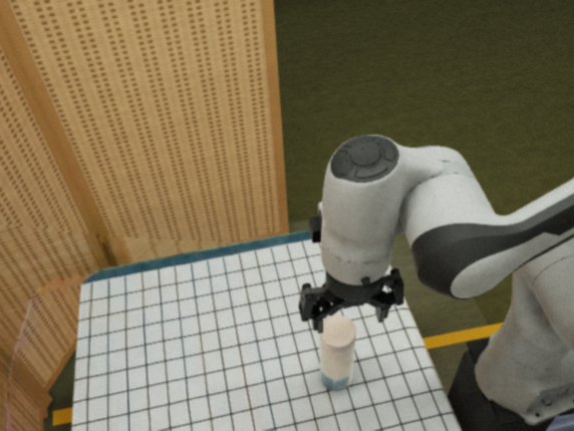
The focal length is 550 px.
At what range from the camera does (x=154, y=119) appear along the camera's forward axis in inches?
65.65

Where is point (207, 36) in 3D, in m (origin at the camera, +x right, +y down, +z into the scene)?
(-0.218, -0.493, 1.529)

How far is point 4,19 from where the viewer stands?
1340 millimetres

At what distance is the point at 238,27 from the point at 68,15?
1.442 feet

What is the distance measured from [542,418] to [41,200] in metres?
1.386

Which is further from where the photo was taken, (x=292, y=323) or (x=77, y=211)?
(x=77, y=211)

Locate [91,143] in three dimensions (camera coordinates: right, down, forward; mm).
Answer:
(-586, -216, 1661)

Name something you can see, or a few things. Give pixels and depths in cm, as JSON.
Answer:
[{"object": "tumbler", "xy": [340, 365], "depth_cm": 99.6}]

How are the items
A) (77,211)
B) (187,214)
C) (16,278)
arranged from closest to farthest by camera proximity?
(16,278) → (77,211) → (187,214)

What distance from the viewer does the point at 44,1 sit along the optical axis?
1341 mm

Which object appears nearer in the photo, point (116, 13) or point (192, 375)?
point (192, 375)

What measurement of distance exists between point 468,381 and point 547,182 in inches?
62.83

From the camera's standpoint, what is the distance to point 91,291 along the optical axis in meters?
1.261

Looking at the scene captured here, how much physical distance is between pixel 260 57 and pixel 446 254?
3.988 feet

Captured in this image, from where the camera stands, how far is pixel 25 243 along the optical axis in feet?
5.191

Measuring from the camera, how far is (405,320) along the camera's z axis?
117.2 cm

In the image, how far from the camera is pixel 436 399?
1.054 m

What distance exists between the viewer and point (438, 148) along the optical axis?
627 mm
